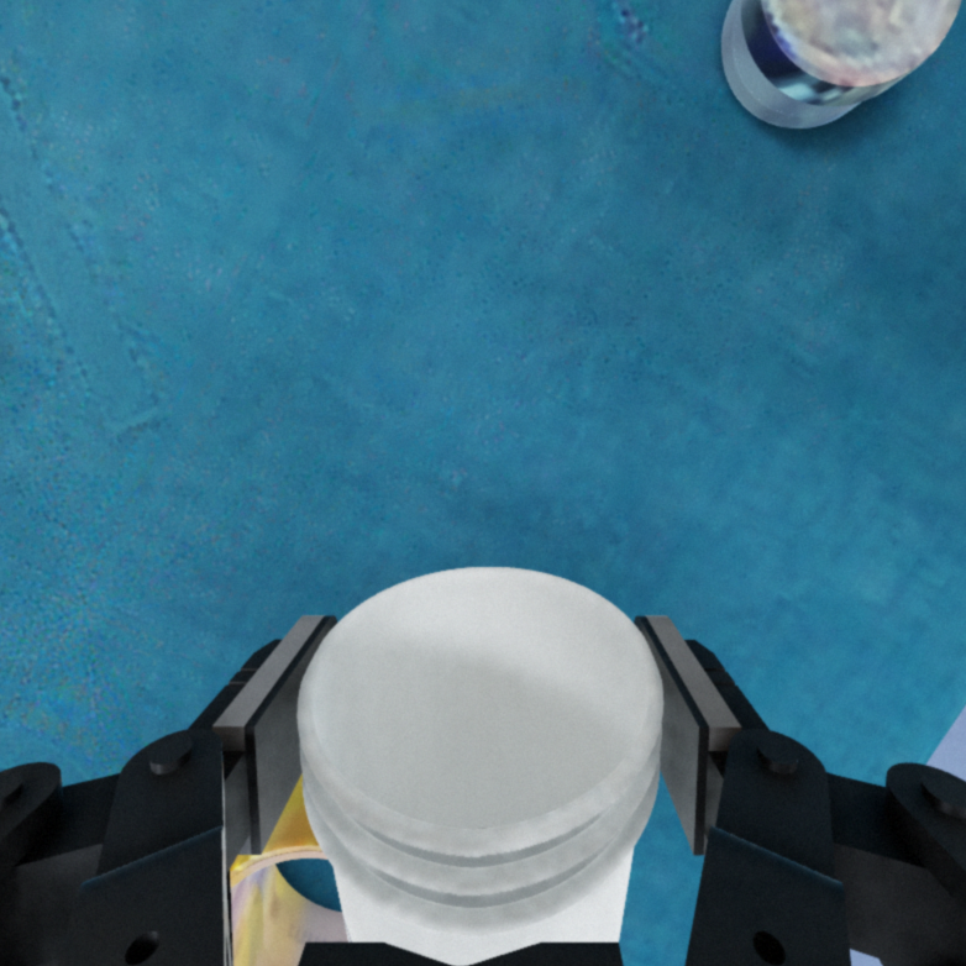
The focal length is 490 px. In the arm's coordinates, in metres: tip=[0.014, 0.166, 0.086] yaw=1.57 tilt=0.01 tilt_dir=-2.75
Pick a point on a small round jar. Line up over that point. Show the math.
Small round jar: at (739, 62)
Where the gripper would land: (489, 609)
Offset right in the image ~ 0.090 m
Offset up in the image ~ 0.175 m
Image right, in the arm's axes = (cos(yaw), sin(yaw)) = (cos(1.57), sin(1.57)) = (0.001, 1.000)
Image up, in the arm's axes = (-sin(yaw), cos(yaw)) = (-1.000, 0.001)
Move = offset right * image right + offset up * image up = 0.090 * (0.001, 1.000) + 0.175 * (-1.000, 0.001) = (-0.175, 0.090) m
Goal = tip + move = (0.014, 0.166) + (-0.175, 0.090) = (-0.161, 0.256) m
Length of the move = sqrt((-0.175)**2 + 0.090**2) = 0.197 m
Lined up before moving (within 0.02 m)? 0.197 >= 0.02, so no
